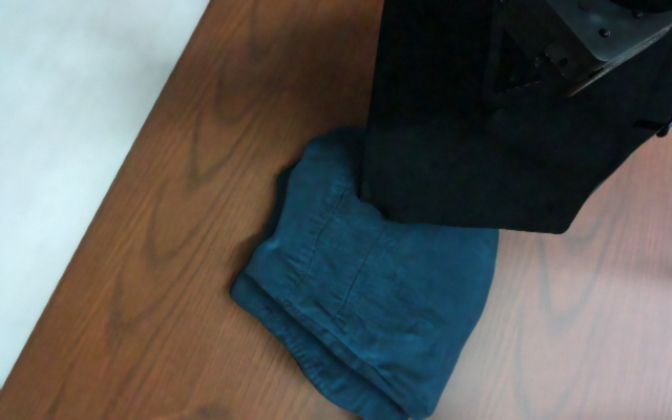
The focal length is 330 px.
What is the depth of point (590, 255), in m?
0.393
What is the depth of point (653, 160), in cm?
41.9
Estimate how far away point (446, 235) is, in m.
0.339
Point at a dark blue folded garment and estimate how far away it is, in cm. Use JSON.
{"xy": [375, 294], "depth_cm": 34.0}
